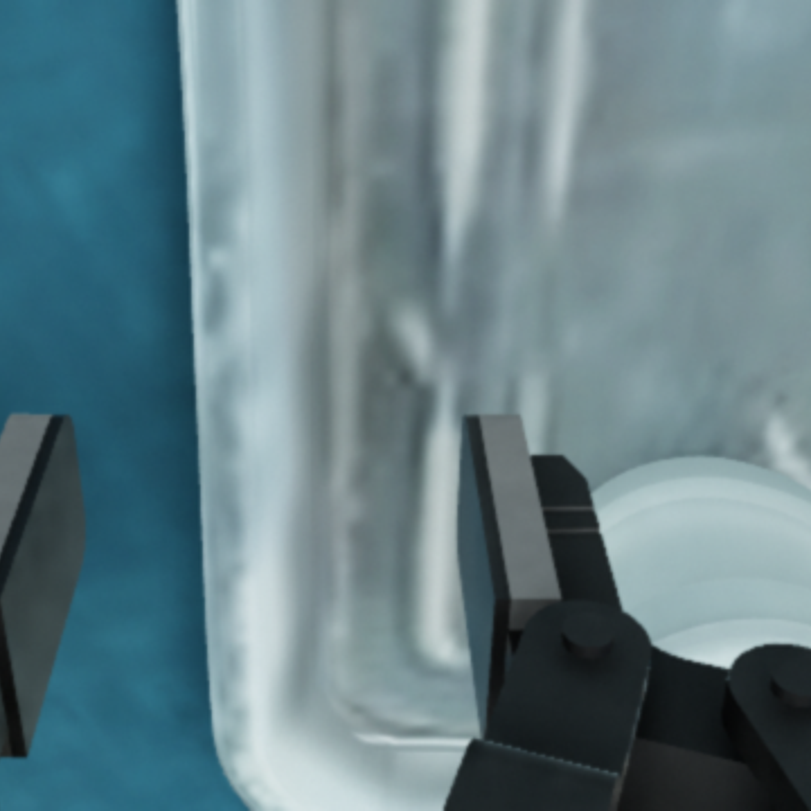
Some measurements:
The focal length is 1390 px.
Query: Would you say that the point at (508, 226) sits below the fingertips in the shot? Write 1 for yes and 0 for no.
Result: 0
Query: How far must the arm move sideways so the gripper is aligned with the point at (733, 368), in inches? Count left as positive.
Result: -3
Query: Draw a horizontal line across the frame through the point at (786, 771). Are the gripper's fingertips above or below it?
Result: above
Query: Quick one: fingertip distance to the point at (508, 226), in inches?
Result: 3
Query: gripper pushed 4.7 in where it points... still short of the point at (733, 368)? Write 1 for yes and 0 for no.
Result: 0
